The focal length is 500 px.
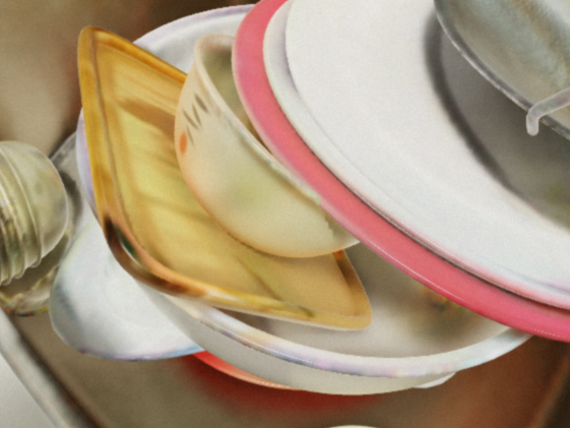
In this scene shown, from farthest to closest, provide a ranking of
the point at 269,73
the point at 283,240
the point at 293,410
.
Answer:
the point at 293,410 → the point at 269,73 → the point at 283,240

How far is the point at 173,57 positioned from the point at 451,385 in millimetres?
317

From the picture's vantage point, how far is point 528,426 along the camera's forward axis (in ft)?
1.083

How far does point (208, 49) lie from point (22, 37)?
0.249 metres

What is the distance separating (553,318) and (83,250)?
0.842ft

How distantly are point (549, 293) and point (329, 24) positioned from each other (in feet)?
0.588

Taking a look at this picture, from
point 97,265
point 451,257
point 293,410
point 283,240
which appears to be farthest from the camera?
point 293,410

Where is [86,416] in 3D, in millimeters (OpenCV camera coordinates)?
(-138, 147, 317)

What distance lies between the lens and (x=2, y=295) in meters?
0.369

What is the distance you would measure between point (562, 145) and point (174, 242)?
207 mm

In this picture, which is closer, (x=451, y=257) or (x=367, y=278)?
(x=451, y=257)

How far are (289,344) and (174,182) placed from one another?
9.0 centimetres

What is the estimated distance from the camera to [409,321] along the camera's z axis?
0.286 metres

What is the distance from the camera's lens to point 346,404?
0.350 metres

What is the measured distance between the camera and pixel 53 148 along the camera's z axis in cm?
45.6

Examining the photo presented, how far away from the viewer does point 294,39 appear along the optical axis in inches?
9.60

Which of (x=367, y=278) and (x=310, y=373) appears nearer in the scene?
(x=310, y=373)

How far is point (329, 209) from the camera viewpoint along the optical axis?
17.7cm

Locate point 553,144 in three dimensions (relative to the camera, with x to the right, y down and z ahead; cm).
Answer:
(14.5, -3.6, 24.1)

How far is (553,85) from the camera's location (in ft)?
0.851

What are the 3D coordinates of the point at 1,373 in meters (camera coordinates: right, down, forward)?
(-0.075, 0.044, 0.114)

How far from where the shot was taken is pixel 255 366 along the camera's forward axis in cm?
20.0

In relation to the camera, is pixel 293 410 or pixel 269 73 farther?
pixel 293 410
